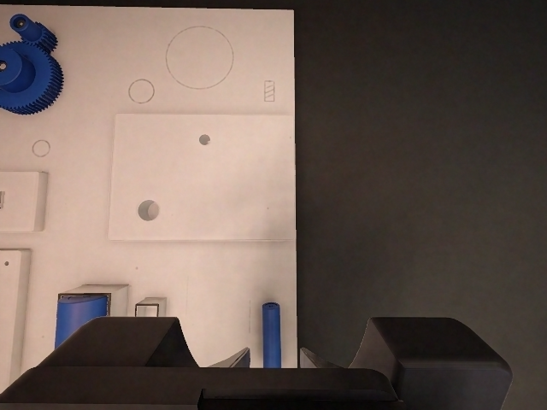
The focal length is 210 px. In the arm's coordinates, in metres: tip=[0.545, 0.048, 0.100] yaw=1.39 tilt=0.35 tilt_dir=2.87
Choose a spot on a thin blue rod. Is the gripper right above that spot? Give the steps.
Thin blue rod: pixel (273, 318)
Spot straight below the gripper: (274, 331)
Offset right in the picture ~ 0.000 m
Offset up in the picture ~ 0.010 m
Picture right, in the arm's axes = (cos(yaw), sin(yaw)) = (cos(1.39), sin(1.39)) = (0.180, 0.984)
Picture up, in the arm's axes = (-sin(yaw), cos(yaw)) = (-0.984, 0.180)
Move = offset right * picture right + offset up * picture up = 0.000 * (0.180, 0.984) + 0.010 * (-0.984, 0.180) = (-0.010, 0.002) m
Goal = tip + move = (0.545, 0.048) + (-0.010, 0.002) = (0.535, 0.050) m
Length of the move = sqrt((-0.010)**2 + 0.002**2) = 0.010 m
Lined up (within 0.02 m)? 0.010 < 0.02, so yes
